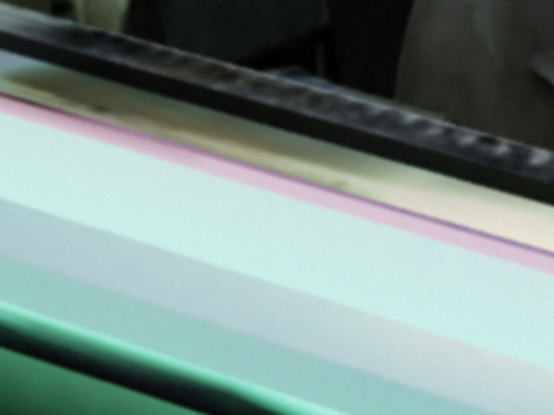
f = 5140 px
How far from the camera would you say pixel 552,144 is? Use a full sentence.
The range from the camera to pixel 552,144 is 2.33 meters.
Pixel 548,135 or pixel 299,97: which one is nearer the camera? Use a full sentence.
Depth-wise, of pixel 548,135 and pixel 299,97, the nearer is pixel 299,97.
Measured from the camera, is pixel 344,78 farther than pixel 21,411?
Yes
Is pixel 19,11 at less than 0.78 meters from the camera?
No
